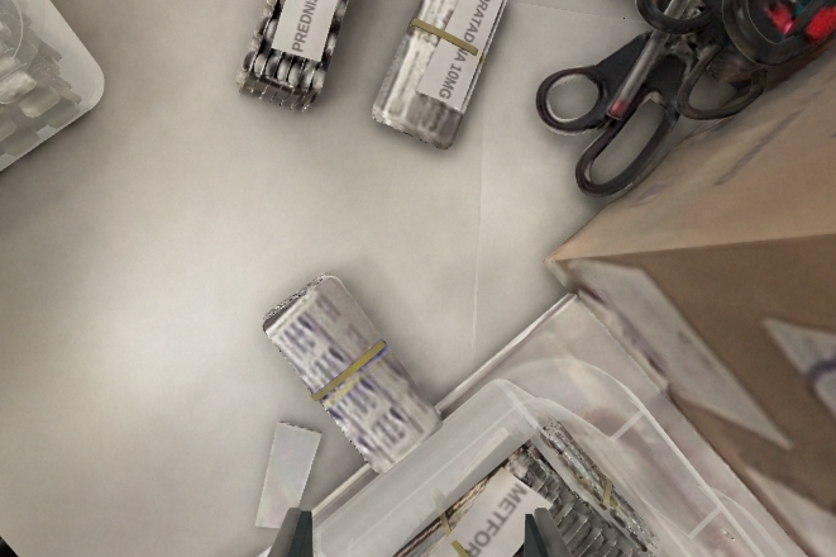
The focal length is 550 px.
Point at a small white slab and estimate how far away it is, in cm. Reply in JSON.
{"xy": [288, 456], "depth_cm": 29.9}
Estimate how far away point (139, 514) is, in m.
0.296
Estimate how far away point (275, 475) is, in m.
0.298
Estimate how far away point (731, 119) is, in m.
0.273
